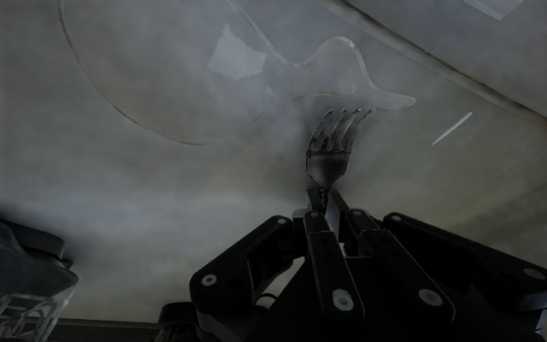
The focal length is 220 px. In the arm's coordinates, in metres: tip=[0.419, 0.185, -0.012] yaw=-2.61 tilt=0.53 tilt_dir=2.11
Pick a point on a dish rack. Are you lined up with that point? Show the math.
Dish rack: pixel (43, 273)
Going straight down, the gripper lands at: (319, 195)
Offset right in the picture ~ -0.288 m
Offset up in the picture ~ -0.100 m
Picture right, in the arm's axes = (cos(yaw), sin(yaw)) = (cos(-2.61), sin(-2.61)) = (-0.862, -0.507)
Picture up, in the arm's axes = (-sin(yaw), cos(yaw)) = (0.507, -0.862)
Move = offset right * picture right + offset up * picture up = -0.288 * (-0.862, -0.507) + (-0.100) * (0.507, -0.862) = (0.198, 0.232) m
Target = tip + move = (0.419, 0.185) + (0.198, 0.232) = (0.617, 0.417) m
Length of the move = sqrt(0.198**2 + 0.232**2) = 0.305 m
Lined up (within 0.02 m)? 0.305 >= 0.02, so no
